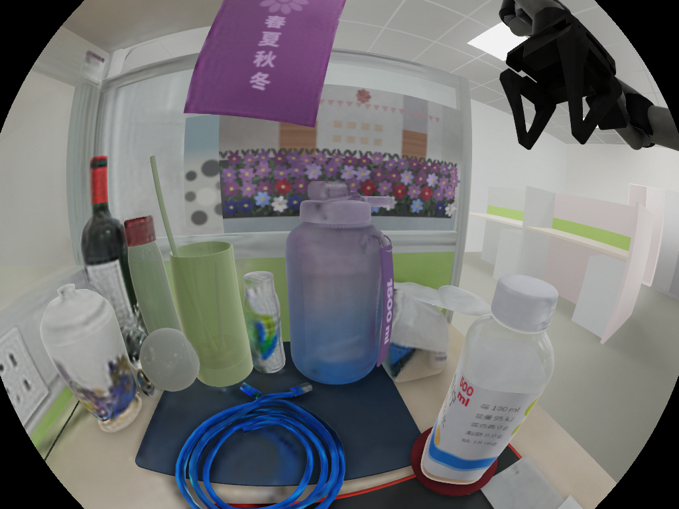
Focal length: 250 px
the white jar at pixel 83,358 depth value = 12.3 centimetres.
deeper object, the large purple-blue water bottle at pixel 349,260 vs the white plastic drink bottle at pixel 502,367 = The large purple-blue water bottle.
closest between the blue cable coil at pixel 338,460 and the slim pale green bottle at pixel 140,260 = The blue cable coil.
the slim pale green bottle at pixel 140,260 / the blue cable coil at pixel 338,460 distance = 29.9 centimetres.
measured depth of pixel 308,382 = 26.2 centimetres.
